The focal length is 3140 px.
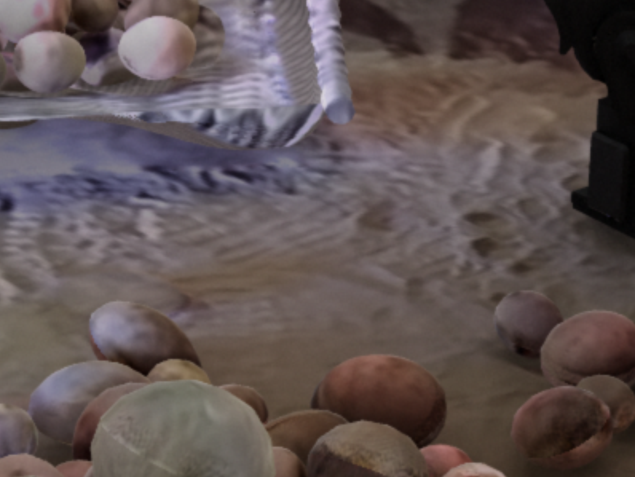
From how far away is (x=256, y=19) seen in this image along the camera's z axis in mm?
1863

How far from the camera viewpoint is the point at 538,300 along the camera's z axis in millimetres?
1460

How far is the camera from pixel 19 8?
1.70 metres

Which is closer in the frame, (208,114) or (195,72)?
(208,114)

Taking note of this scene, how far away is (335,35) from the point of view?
65.64 inches

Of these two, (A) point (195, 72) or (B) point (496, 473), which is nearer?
(B) point (496, 473)

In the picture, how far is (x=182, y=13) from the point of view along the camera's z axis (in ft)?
5.68

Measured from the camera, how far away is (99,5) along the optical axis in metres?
1.73

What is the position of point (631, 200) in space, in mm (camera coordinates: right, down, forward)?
(157, -19, 1576)

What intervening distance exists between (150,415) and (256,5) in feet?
2.82

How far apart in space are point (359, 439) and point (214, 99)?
0.45m

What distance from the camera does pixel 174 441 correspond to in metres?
1.04

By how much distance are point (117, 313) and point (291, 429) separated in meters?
0.13

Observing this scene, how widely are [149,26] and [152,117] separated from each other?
93 millimetres

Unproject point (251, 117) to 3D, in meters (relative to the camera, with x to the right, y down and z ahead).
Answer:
(-0.034, -0.063, 1.621)

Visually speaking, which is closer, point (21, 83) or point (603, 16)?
point (603, 16)

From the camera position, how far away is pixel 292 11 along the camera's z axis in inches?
73.95
